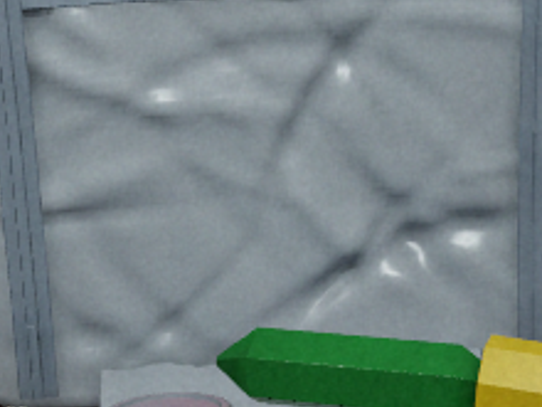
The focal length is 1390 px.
Input: From the camera's point of view, which is nearer: the crystal at x=299, y=381 or the spot at pixel x=259, y=228?
(a) the crystal at x=299, y=381
(b) the spot at pixel x=259, y=228
Output: a
Input: Can you measure the brown rod at x=508, y=403 to the spot at pixel x=417, y=193?
(a) 0.330 meters
(b) 0.521 meters
Output: a
Input: At what distance from the camera does the brown rod at x=508, y=403 appear?
(a) 0.255 meters
(b) 0.512 meters
(c) 1.027 meters
Output: b
Input: Tell me how far into the scene the spot at pixel x=378, y=371 sits, measured from the camera.
(a) 0.324 meters
(b) 0.869 meters
(c) 0.531 meters
(d) 0.198 meters
Output: c
